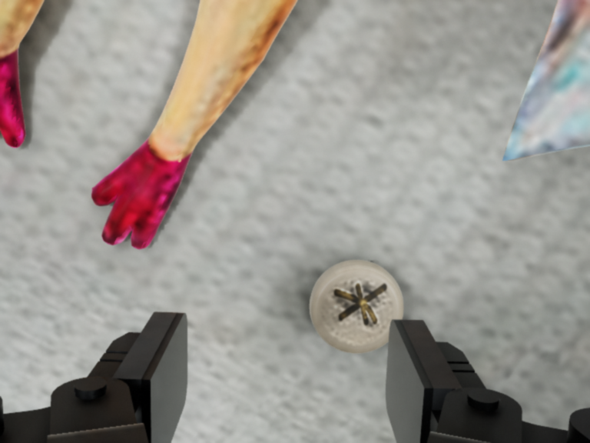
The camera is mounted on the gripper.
Q1. How far does the rubber chicken at (x=213, y=66) lie from the point of view of this shot, in centimeters? Round it. Use a full sentence.
A1. The rubber chicken at (x=213, y=66) is at a depth of 17 centimetres.

Q2. Figure out whether the spot at pixel (x=202, y=130) or the spot at pixel (x=571, y=136) is nearer the camera. Use a full sentence.
A2. Looking at the spot at pixel (x=571, y=136) and the spot at pixel (x=202, y=130), the camera sits closer to the spot at pixel (x=571, y=136).

Q3. Which one's nearer, the spot at pixel (x=450, y=361) or the spot at pixel (x=140, y=181)? Use a full sentence.
A3. Of the two, the spot at pixel (x=450, y=361) and the spot at pixel (x=140, y=181), the one nearest the camera is the spot at pixel (x=450, y=361).

Q4. So how far away from us is the spot at pixel (x=10, y=55) in this picture, in centimeters? Round it. Use a full sentence.
A4. The camera's distance to the spot at pixel (x=10, y=55) comes out to 18 centimetres.

Q5. I'm trying to figure out if the spot at pixel (x=560, y=436) or the spot at pixel (x=171, y=398) is closer to the camera. Which? Use a full sentence.
A5. Comparing the spot at pixel (x=560, y=436) and the spot at pixel (x=171, y=398), the smaller distance from the camera belongs to the spot at pixel (x=560, y=436).

